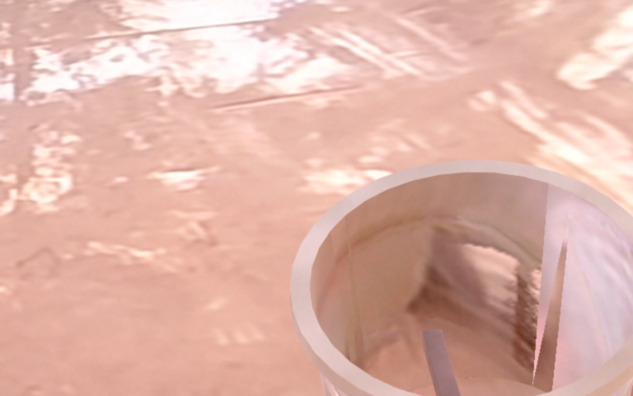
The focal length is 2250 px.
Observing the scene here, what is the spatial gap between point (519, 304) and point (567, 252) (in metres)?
0.070

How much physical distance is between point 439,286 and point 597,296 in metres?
0.119

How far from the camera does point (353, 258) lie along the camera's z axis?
1.552 metres

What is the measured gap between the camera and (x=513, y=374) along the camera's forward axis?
1.655m

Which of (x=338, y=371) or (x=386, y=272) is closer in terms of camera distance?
(x=338, y=371)

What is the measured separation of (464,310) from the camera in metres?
1.627

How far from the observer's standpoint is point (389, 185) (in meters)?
1.548

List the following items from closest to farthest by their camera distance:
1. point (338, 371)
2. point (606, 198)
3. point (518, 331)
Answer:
point (338, 371)
point (606, 198)
point (518, 331)

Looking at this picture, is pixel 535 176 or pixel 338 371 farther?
pixel 535 176

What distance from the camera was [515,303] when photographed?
161.6cm

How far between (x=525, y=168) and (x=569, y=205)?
0.132 ft

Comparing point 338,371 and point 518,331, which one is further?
point 518,331

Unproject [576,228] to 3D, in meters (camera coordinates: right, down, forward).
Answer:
(0.179, 0.021, 1.547)

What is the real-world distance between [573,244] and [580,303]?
0.047 meters

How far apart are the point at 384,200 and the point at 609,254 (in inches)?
6.21

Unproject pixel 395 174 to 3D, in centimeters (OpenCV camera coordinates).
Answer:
(5.4, -1.6, 155.6)

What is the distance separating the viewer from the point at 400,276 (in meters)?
1.593

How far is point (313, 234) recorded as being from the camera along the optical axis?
1.513 metres

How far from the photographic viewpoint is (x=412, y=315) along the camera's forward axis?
1618 millimetres

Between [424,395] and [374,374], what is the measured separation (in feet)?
0.162

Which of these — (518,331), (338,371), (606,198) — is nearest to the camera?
(338,371)

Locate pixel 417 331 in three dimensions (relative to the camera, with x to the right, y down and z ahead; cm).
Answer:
(7.3, 9.6, 162.9)

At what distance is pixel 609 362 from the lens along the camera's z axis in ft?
4.630
